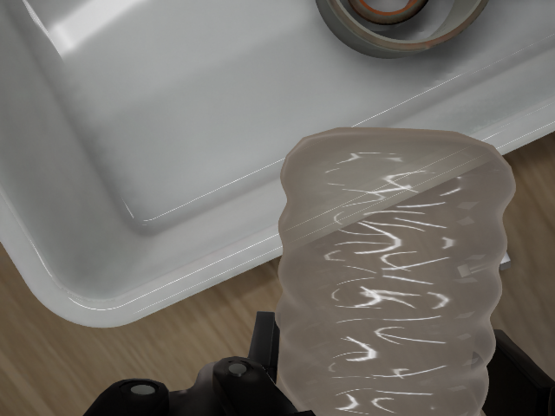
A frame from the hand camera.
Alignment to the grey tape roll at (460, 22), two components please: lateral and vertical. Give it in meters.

Right by 0.055 m, up by 0.115 m.

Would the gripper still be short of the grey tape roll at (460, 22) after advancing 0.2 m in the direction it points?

No.

